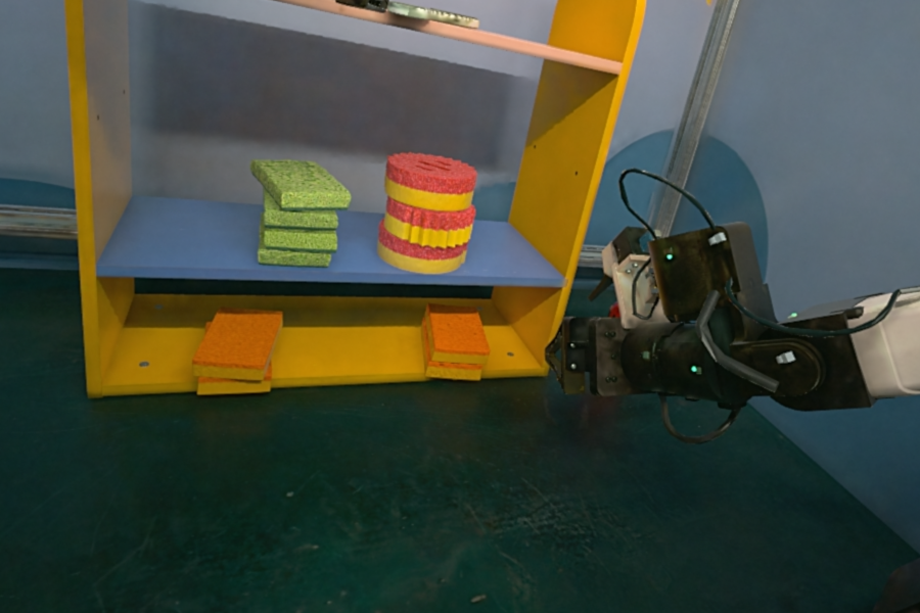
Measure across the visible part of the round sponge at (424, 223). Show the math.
Actual span ≈ 9.8 cm
Opposite edges: (384, 218), (472, 229)
Span in pixels = √((472 - 384)² + (229 - 218)²) = 89 px
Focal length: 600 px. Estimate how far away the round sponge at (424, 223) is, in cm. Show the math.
Distance from the camera = focal length · actual span / span in pixels = 600 · 9.8 / 89 = 66.1 cm
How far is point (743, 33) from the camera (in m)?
0.963
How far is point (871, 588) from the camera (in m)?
0.568
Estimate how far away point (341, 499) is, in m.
0.534
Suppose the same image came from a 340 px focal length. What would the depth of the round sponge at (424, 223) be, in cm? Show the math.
Distance from the camera = focal length · actual span / span in pixels = 340 · 9.8 / 89 = 37.4 cm
